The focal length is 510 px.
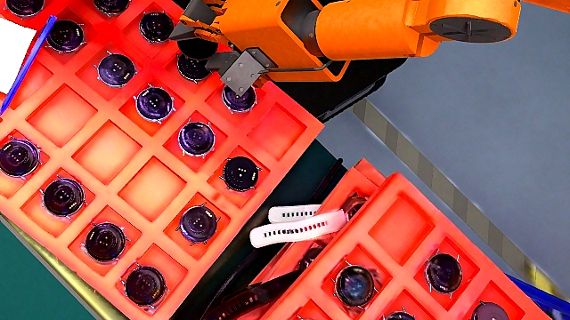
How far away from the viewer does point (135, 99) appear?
0.626 meters

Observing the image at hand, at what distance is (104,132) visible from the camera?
61.4cm

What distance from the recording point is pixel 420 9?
0.313 meters

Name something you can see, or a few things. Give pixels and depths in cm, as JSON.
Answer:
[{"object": "red tray", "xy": [390, 231], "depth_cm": 56.6}, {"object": "long black watch strap", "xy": [279, 284], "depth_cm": 53.9}]

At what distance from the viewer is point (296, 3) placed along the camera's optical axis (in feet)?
1.277

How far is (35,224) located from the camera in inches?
22.15

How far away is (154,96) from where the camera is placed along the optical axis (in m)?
0.627

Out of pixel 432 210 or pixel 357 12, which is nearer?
pixel 357 12

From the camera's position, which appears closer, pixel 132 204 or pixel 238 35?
pixel 238 35

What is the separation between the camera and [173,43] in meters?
0.650

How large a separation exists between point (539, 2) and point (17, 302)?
1.181 feet

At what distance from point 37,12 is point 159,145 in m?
0.226

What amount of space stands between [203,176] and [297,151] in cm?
12.2

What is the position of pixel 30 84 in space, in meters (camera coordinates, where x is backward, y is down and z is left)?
(-0.609, -0.091, 0.303)

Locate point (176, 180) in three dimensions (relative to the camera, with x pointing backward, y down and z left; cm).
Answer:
(-61.7, 2.4, 13.0)

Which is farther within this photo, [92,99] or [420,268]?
[92,99]

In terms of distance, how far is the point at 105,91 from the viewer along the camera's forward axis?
626 mm

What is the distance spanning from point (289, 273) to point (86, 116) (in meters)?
0.306
